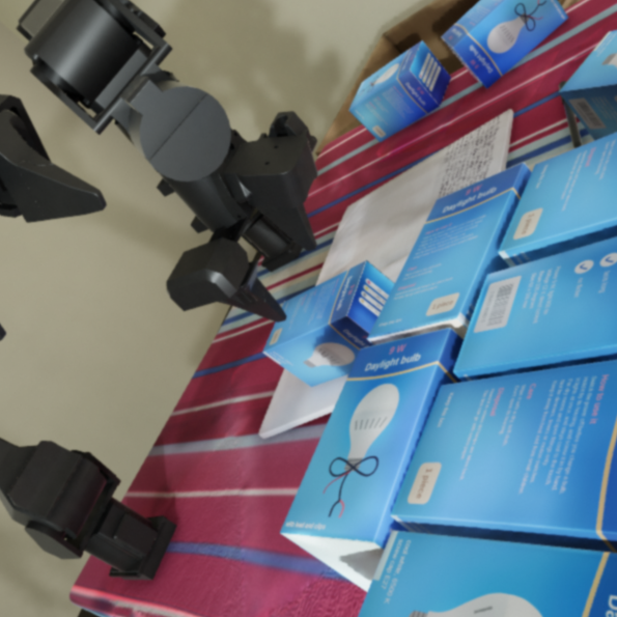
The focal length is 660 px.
### Which one is more distant from the lens: the spot at (579, 232) or the blue bulb box seen at (495, 41)?
the blue bulb box seen at (495, 41)

### Please tell me the depth of the spot at (520, 442) as seen from the camera.
roughly 24.7 cm

### Looking at this photo, what's the depth of the spot at (173, 450)?
roughly 81.1 cm

